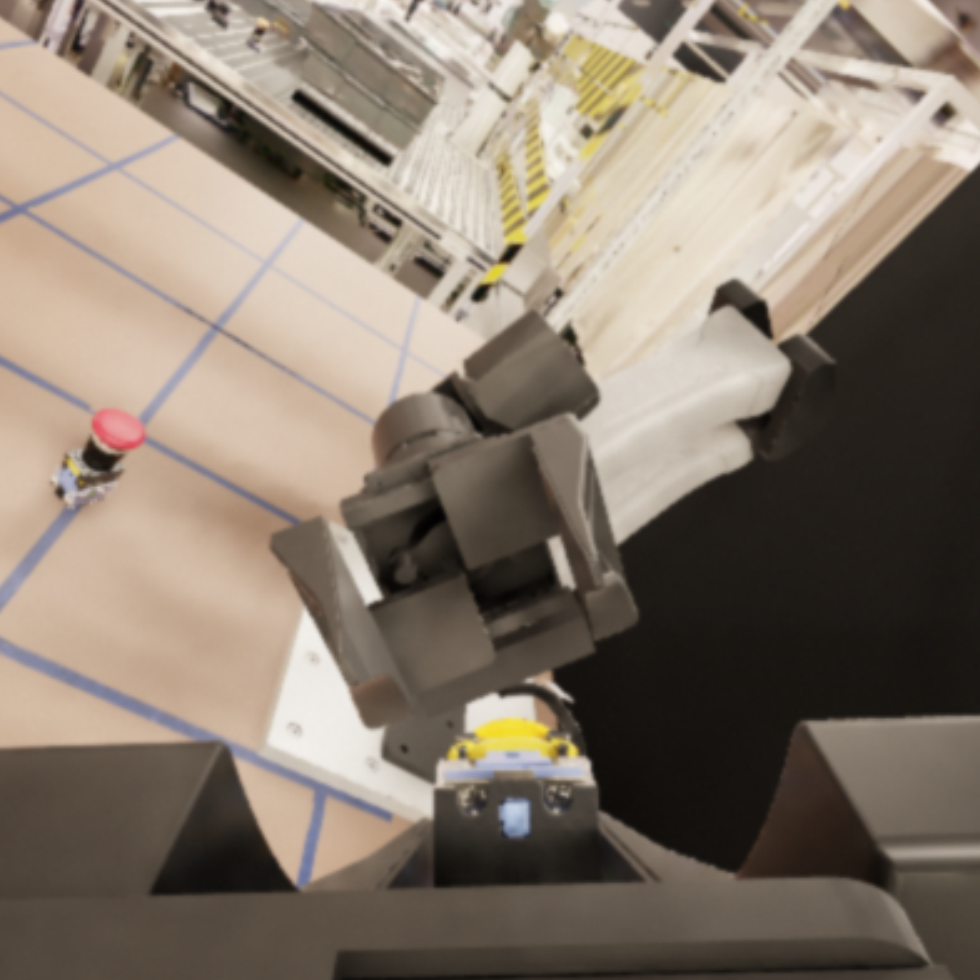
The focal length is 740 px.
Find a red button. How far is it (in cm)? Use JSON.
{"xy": [115, 427], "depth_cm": 54.6}
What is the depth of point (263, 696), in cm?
55.0
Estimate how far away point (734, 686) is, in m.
1.138
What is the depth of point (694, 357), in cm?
48.1
